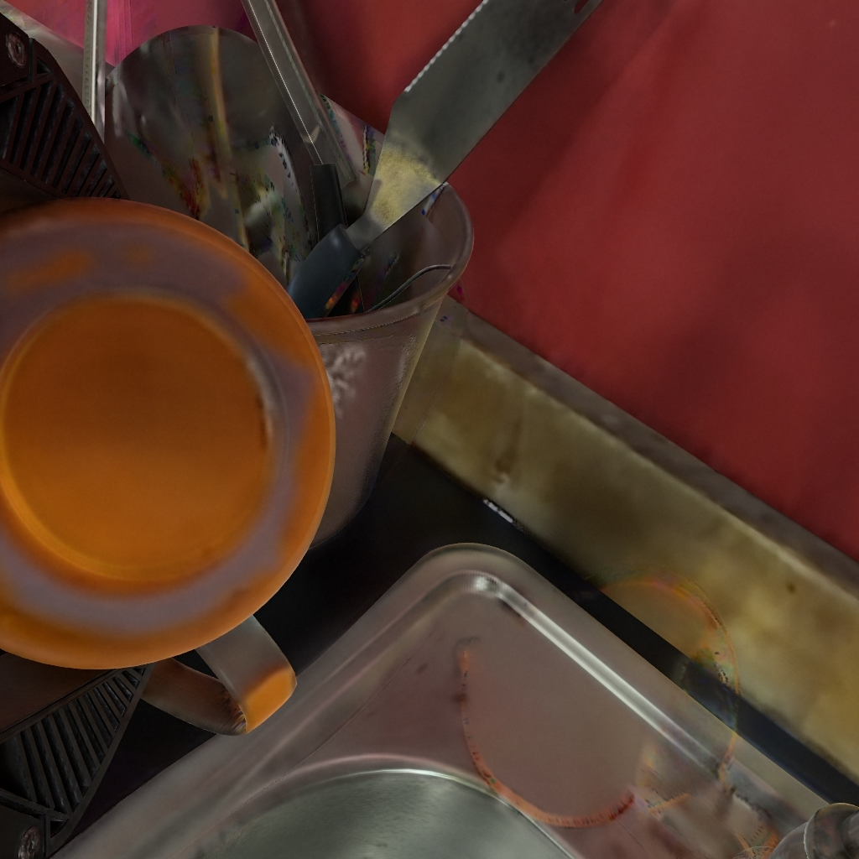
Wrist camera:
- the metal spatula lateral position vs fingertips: Right by 5cm.
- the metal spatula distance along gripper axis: 16cm.
